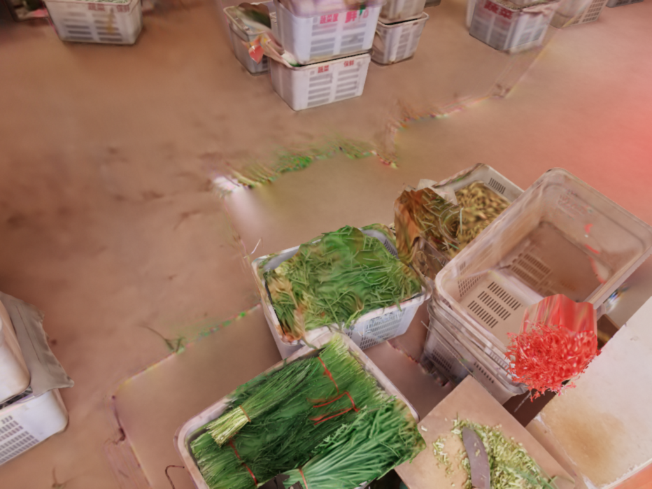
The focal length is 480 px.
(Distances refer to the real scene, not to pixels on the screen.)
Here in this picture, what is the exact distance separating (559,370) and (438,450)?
45.2 centimetres

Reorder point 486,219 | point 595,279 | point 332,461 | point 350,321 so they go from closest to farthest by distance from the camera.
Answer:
point 332,461
point 350,321
point 595,279
point 486,219

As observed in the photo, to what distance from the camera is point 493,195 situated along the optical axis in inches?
96.58

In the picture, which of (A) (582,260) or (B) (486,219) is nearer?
(A) (582,260)

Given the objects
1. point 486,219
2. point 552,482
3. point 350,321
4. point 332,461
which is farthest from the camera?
point 486,219

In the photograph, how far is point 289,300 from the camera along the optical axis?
184.3cm

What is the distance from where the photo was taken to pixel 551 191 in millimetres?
1901

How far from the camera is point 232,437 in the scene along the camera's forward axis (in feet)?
4.864

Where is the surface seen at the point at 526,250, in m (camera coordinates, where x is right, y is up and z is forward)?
(0.866, -0.026, 2.063)

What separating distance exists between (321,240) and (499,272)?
77.7cm

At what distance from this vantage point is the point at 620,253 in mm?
1830

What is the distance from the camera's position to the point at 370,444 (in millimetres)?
1306

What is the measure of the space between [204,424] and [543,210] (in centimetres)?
156.5

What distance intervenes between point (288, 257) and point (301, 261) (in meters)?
0.109

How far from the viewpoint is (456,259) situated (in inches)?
69.63

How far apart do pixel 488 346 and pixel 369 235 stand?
0.726m

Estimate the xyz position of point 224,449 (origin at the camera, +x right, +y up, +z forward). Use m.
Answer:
(-0.321, -0.647, 1.513)

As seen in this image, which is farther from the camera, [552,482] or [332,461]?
[552,482]

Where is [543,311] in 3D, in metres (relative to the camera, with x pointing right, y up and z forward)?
(0.620, -0.190, 1.366)

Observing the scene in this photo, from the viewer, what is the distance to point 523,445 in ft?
4.927

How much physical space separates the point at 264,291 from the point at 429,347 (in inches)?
29.70

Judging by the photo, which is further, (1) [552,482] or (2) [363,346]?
(2) [363,346]

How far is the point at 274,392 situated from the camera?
5.077 ft
